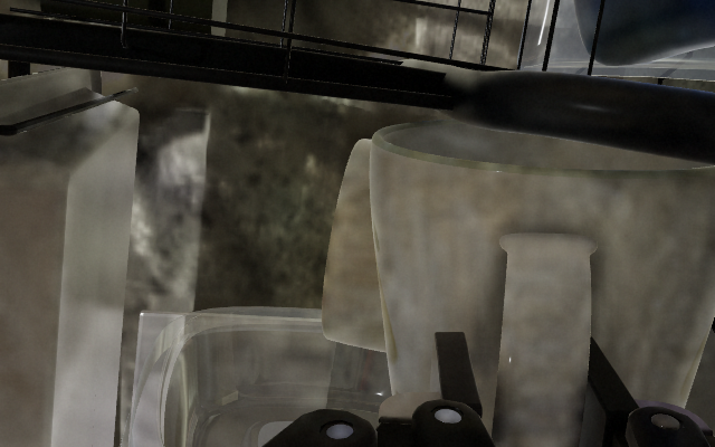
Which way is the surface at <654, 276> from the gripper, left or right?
Right

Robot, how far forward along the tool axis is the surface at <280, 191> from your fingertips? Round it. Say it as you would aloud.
Twenty-five centimetres

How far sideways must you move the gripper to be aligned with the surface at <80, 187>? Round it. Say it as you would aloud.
Twelve centimetres to the left

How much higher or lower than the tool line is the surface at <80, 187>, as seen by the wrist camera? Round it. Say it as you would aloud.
Four centimetres up

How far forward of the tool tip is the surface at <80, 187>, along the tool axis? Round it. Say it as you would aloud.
Four centimetres

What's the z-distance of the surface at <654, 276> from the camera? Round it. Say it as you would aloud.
Seventeen centimetres

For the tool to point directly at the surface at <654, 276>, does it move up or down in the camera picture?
Up

